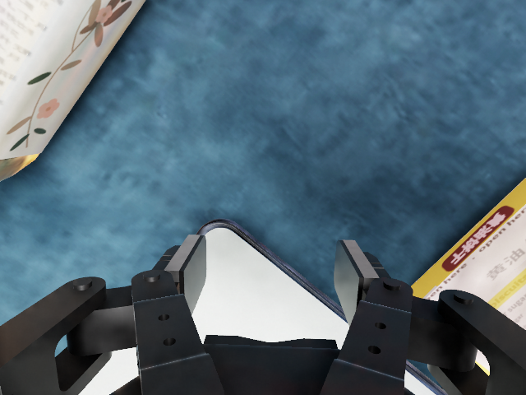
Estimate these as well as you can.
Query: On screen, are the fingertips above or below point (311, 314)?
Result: above
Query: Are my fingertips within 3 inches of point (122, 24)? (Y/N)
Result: N
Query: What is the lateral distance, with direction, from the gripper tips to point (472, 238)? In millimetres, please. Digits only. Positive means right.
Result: 109
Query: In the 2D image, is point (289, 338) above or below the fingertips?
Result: below
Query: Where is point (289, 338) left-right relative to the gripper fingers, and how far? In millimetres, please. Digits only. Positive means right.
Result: 11
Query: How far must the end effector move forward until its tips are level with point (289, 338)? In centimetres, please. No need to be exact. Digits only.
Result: 4
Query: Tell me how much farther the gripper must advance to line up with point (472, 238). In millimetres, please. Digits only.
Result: 42
